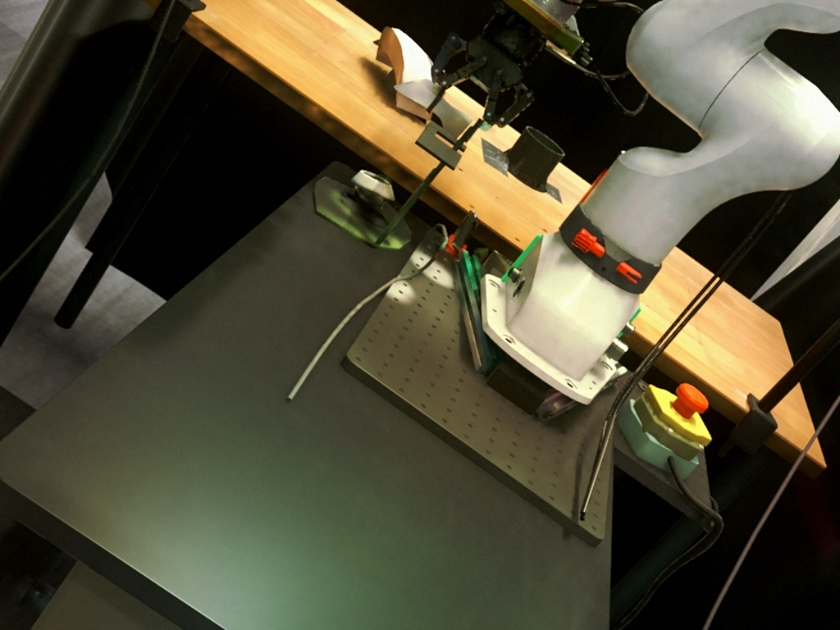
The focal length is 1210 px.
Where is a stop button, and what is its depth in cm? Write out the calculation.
Pixel: (680, 435)
Opposite edges: (627, 401), (707, 444)
Span in the image = √((707 − 627)² + (444 − 401)²) = 91 px
True span ≈ 10.4 cm
Distance from the camera = focal length × true span / span in the image = 1210 × 10.4 / 91 = 138.3 cm
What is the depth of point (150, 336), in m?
0.986
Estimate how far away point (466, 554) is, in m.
1.012
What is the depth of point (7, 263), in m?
2.272
